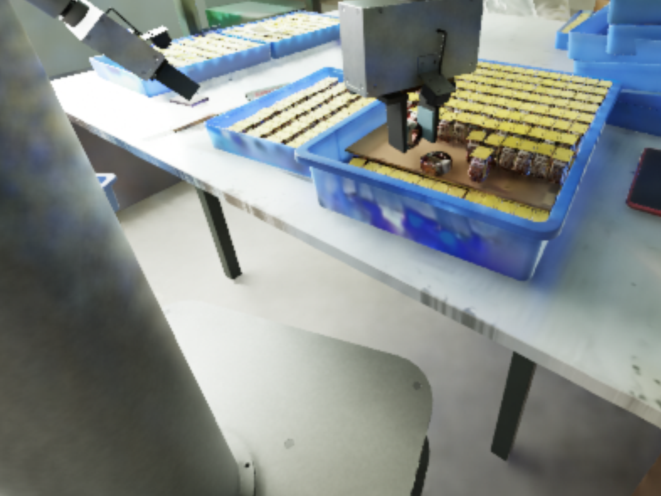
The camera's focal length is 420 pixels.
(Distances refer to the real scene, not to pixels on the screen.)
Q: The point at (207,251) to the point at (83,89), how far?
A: Around 80.0 cm, point to point.
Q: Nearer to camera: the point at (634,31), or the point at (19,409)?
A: That would be the point at (19,409).
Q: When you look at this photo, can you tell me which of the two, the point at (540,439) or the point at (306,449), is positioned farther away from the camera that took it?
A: the point at (540,439)
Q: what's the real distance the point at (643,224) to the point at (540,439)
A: My estimate is 73.9 cm.
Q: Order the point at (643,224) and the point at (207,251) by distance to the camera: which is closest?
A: the point at (643,224)
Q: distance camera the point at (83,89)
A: It's 92.4 cm away.
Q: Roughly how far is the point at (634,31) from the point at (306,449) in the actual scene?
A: About 75.3 cm apart.
